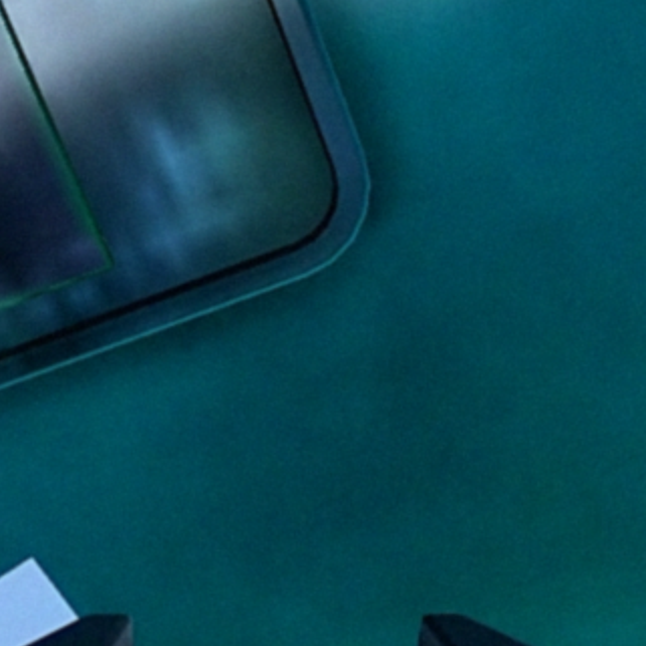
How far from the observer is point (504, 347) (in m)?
0.121

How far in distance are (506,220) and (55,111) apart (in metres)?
0.040

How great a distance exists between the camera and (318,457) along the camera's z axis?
124 mm

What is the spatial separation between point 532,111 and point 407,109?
0.011m

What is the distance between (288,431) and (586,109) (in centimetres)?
3.9

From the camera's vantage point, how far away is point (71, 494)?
124 millimetres

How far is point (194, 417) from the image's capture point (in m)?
0.122

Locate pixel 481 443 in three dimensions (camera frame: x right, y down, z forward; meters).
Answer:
(0.015, 0.011, 0.124)

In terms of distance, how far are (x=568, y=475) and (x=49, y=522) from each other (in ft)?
0.161

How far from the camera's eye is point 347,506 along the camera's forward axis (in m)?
0.125

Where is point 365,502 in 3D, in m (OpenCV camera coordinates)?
(0.004, 0.017, 0.125)

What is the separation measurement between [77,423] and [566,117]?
52 mm

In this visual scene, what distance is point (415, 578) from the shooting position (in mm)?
128

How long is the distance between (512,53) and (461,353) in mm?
27

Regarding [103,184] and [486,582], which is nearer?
[103,184]

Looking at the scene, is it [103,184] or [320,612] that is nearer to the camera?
[103,184]

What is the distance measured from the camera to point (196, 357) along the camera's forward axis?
0.120 meters

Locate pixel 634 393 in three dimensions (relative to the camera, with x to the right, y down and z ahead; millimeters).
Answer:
(29, 6, 123)

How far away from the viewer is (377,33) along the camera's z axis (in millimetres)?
112

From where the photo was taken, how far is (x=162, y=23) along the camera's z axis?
104 millimetres
